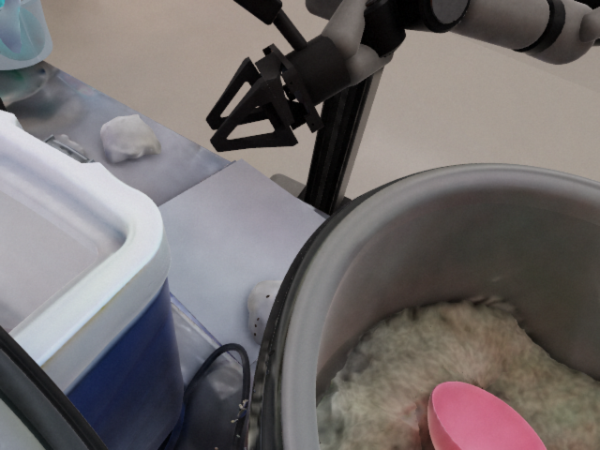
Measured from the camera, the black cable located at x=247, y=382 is 49.6 cm away.
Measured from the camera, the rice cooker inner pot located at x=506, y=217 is 35.7 cm away.
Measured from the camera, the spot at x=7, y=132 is 25.2 cm away.
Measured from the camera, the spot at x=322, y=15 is 78.4 cm away.
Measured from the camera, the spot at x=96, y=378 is 22.1 cm away.
